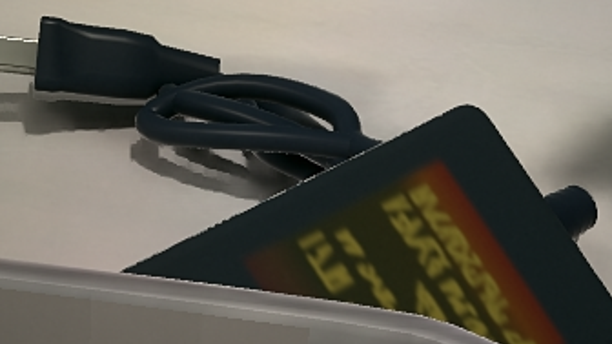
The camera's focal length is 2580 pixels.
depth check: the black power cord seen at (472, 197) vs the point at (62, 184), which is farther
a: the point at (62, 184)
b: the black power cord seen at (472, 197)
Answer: a
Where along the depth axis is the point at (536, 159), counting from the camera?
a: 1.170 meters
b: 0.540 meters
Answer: b
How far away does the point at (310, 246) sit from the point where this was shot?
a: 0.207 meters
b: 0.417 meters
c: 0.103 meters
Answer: b
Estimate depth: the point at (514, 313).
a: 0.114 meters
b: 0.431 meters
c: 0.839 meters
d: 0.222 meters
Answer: b
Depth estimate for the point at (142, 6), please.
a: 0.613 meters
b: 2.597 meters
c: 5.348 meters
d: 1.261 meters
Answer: a
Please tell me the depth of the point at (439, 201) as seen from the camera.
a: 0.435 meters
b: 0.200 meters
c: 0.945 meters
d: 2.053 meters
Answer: a
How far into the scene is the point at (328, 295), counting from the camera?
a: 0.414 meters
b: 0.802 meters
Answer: a
